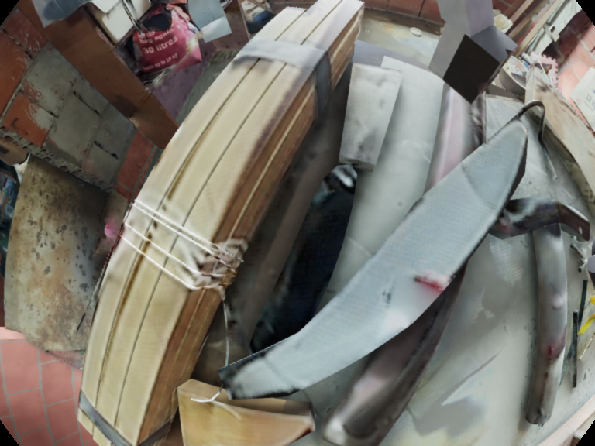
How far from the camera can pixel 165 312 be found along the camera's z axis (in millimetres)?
84

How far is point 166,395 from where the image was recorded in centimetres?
9.1

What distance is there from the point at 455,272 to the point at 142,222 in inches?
5.51

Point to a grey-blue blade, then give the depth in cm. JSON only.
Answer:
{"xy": [468, 214], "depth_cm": 9.7}

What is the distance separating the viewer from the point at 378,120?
0.131m

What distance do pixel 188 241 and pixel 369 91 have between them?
13.5cm

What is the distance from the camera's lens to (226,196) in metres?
0.092

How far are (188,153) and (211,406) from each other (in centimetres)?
12.6

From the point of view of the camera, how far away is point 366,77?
14.0cm

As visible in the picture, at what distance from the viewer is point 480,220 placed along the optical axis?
0.095 m

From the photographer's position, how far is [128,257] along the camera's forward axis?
9.1 cm

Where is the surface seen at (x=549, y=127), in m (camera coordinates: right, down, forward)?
(0.212, -0.081, 0.116)

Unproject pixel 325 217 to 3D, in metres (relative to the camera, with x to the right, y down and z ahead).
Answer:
(0.014, -0.003, 0.121)

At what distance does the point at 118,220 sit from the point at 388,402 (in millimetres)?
1301

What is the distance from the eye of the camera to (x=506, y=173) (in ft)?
0.318

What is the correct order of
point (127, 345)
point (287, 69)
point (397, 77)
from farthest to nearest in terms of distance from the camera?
point (397, 77), point (287, 69), point (127, 345)

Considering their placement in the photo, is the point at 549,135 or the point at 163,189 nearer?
the point at 163,189

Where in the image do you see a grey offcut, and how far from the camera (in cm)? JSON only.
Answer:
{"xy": [376, 87], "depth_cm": 13.7}

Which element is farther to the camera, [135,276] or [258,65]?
[258,65]
